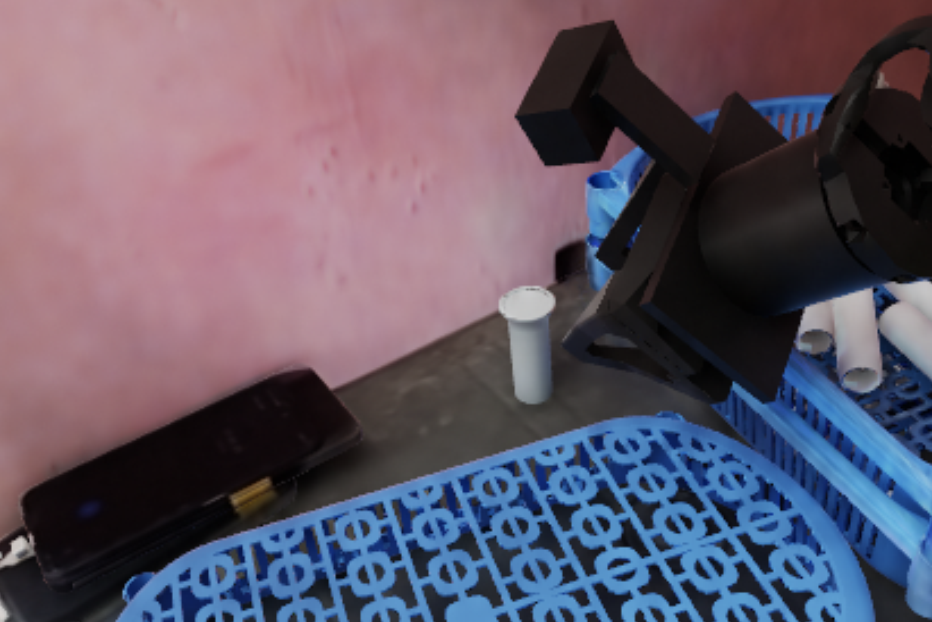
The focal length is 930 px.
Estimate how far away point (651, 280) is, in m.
0.328
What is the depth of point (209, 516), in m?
0.480
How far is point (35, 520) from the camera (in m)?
0.485
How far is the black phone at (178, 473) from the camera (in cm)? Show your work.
Real size ~ 17.5 cm
Opposite edges: (34, 547), (335, 393)
Size in the image = sqrt((335 - 34)**2 + (547 - 393)**2) = 338 px
Distance = focal length * real size / size in the image = 930 * 17.5 / 338 = 48.2 cm
